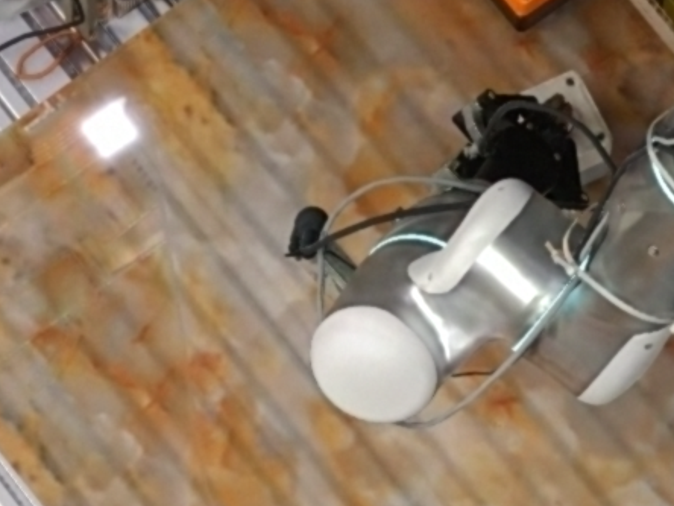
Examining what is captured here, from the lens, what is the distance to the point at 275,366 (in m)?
4.241

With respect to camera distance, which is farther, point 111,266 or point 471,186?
point 111,266

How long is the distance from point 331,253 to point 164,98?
379 mm

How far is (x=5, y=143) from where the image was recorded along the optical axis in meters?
4.307

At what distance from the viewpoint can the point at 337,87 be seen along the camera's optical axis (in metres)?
4.327

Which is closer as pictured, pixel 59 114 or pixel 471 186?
pixel 471 186

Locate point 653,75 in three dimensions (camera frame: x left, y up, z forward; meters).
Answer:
(-0.256, 0.144, 4.332)

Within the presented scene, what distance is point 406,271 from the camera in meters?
3.868

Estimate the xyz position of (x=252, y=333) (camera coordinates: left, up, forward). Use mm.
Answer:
(67, -64, 4251)

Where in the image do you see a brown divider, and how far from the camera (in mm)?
(662, 25), 4107 mm

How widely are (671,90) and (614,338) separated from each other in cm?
58.2

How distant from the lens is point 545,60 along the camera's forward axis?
14.226ft

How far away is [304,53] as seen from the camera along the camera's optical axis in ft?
14.228

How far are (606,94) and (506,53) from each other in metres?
0.088

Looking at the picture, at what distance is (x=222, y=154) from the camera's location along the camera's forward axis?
4305 millimetres

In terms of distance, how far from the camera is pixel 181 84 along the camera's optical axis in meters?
4.327

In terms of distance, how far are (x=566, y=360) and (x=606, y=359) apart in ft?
0.099
